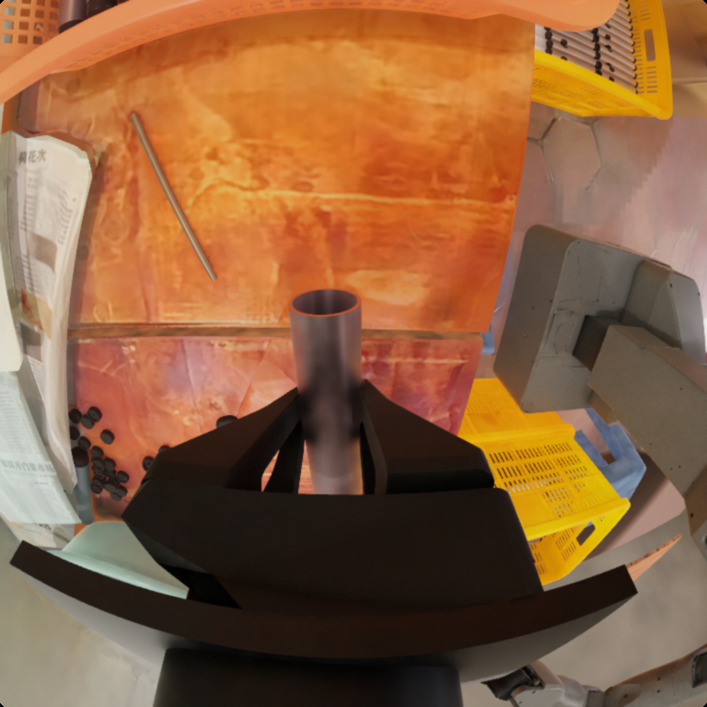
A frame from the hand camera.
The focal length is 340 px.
Input: You're trying to reach the grey cylinder at (83,500). Move left or right?
Output: left
Input: Looking at this wrist-camera photo, should the end effector go up or down to be pointed right at the grey cylinder at (83,500)?
Output: down
Input: Is the grey cylinder at (83,500) beyond where the jaws end up after a 3.1 cm advance along their pointing direction? Answer yes or no.
Output: yes
